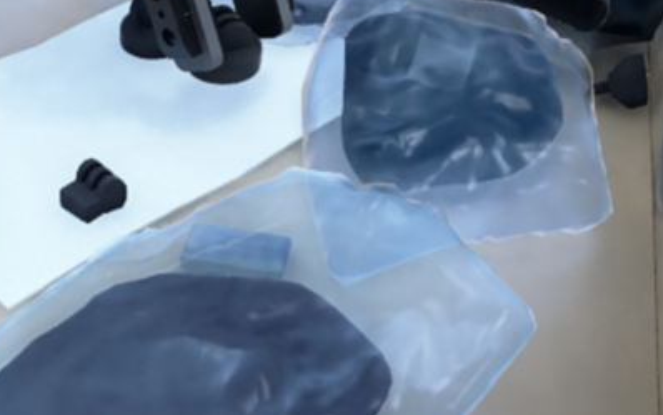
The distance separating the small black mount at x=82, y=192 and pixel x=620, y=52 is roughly 244 mm.
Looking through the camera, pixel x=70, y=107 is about 415 mm away.
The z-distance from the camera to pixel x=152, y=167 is 393 mm.
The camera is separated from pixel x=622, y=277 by 381 mm.
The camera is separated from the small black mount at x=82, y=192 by 366 mm.
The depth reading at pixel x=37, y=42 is 452 mm.
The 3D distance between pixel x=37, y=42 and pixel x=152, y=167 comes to 97 mm.
